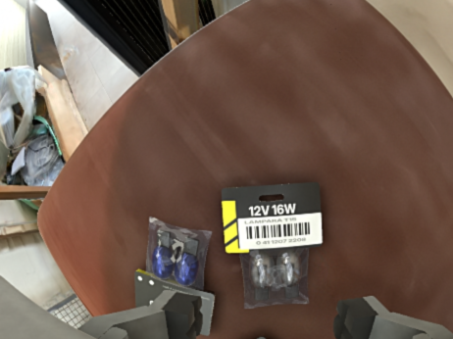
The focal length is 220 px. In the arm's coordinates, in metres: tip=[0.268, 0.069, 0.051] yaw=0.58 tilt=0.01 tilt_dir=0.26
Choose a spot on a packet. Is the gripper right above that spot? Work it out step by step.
Packet: at (273, 247)
Going straight down, the gripper lands at: (267, 274)
Error right in the picture ~ 0.003 m
Error up in the picture ~ 0.015 m
Picture right, in the arm's axes = (cos(yaw), sin(yaw)) = (cos(0.58), sin(0.58)) = (0.836, 0.548)
Picture up, in the arm's axes = (-sin(yaw), cos(yaw)) = (-0.548, 0.836)
Move = error right * picture right + error up * picture up = 0.003 * (0.836, 0.548) + 0.015 * (-0.548, 0.836) = (-0.006, 0.014) m
Target = tip + move = (0.268, 0.069) + (-0.006, 0.014) = (0.262, 0.083) m
Length of the move = sqrt((-0.006)**2 + 0.014**2) = 0.015 m
Lined up (within 0.02 m)? 0.015 < 0.02, so yes
